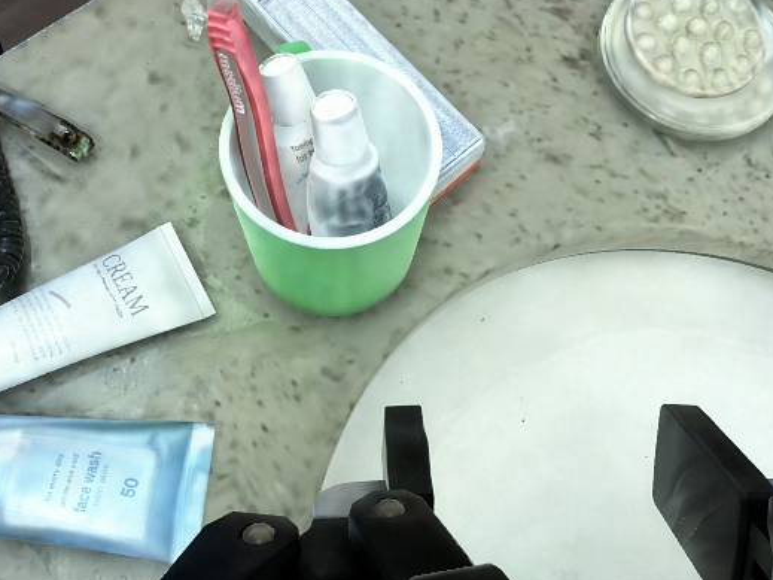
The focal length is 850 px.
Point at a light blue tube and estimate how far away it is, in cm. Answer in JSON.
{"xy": [146, 513], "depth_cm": 31.9}
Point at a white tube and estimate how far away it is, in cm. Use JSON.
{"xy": [88, 316], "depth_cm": 33.1}
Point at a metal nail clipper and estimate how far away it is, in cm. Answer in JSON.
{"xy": [35, 115], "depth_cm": 37.2}
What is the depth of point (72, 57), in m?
0.398
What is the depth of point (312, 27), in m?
0.372
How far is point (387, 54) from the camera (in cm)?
36.8
